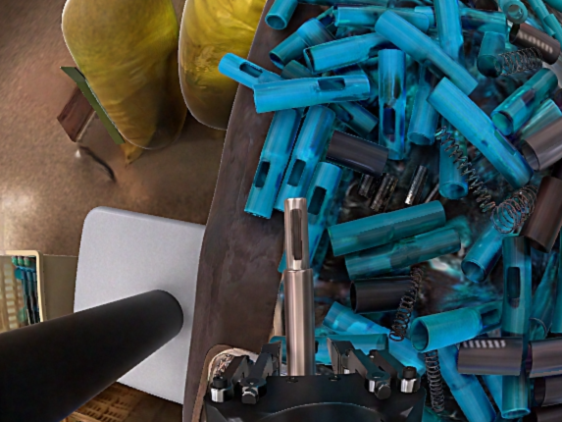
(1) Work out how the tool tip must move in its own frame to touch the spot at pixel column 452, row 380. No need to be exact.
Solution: 0.15m to the right, 0.06m down, 0.02m forward
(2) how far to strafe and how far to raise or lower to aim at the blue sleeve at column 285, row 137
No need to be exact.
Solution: 0.02m to the left, 0.18m up
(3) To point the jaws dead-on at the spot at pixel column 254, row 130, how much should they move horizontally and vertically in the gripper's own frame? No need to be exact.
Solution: 0.05m to the left, 0.21m up
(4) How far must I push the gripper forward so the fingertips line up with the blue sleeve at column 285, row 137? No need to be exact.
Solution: 0.06m
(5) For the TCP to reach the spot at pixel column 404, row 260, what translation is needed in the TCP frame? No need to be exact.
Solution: 0.10m to the right, 0.06m up, 0.05m forward
